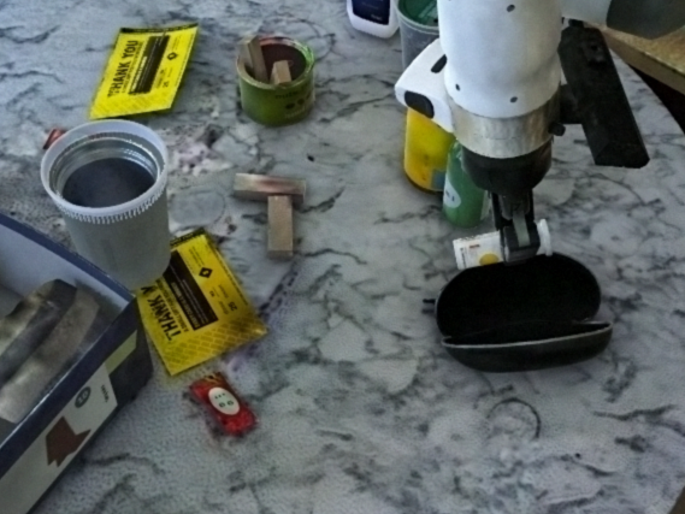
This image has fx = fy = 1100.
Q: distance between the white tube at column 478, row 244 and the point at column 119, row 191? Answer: Roughly 14.1 inches.
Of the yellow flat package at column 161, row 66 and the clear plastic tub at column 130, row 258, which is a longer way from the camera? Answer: Looks like the yellow flat package.
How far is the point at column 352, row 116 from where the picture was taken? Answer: It's roughly 49.6 inches from the lens.
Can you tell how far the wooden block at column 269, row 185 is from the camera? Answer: Its depth is about 46.1 inches.
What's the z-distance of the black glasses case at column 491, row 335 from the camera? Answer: It's roughly 41.5 inches from the lens.
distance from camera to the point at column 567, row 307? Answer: It's about 42.4 inches away.
